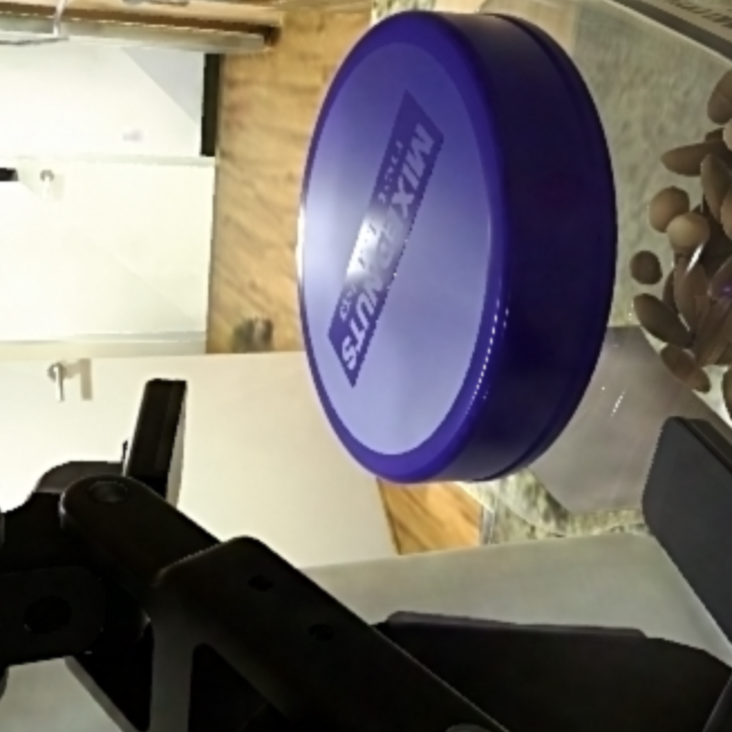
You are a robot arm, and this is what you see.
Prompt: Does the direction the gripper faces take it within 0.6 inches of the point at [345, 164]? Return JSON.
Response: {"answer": false}

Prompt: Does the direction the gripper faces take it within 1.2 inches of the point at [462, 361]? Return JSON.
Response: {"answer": true}

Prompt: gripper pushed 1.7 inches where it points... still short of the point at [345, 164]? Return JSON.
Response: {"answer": true}

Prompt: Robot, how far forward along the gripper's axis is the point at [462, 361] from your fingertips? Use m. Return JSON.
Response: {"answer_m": 0.009}

